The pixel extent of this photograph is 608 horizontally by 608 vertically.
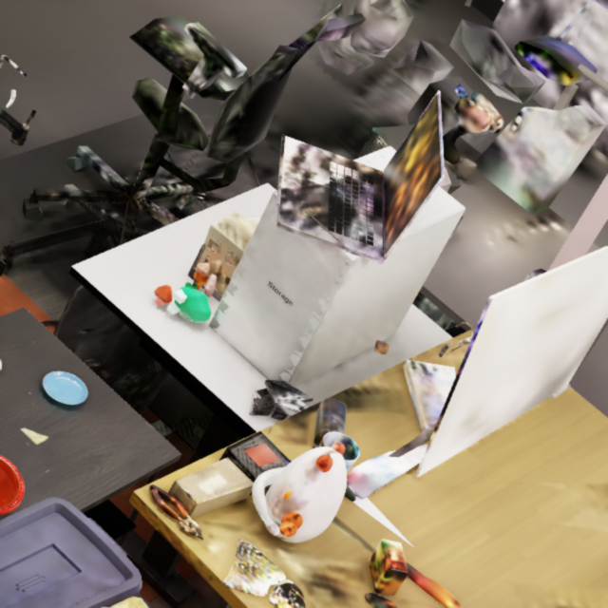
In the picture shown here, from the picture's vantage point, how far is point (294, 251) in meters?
4.251

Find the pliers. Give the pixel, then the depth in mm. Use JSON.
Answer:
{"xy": [189, 526], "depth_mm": 3738}

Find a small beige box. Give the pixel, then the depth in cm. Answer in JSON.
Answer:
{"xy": [199, 487], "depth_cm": 378.4}

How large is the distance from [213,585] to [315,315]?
0.808 m

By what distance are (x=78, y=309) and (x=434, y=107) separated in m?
1.409

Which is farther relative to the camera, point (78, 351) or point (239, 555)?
point (78, 351)

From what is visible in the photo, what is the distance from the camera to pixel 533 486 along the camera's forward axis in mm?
4294

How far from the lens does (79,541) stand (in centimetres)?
344.8

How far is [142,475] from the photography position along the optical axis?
12.624 ft

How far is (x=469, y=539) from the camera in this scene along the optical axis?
4.066m

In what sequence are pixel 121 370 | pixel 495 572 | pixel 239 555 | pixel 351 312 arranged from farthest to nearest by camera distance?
pixel 121 370 → pixel 351 312 → pixel 495 572 → pixel 239 555

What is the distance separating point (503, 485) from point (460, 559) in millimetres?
305

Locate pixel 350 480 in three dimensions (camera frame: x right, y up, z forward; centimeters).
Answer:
(9.9, -38.1, 405.1)

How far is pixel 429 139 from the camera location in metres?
4.233

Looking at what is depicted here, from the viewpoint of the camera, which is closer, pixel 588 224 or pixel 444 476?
pixel 444 476

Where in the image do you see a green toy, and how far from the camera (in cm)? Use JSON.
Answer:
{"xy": [201, 313], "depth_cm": 442.2}

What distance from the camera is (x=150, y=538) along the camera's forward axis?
4.647 m

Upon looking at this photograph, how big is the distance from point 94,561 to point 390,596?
0.709 m

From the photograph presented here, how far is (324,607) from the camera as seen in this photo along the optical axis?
3731mm

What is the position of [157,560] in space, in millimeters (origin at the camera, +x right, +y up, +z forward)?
(-364, -635, 4654)
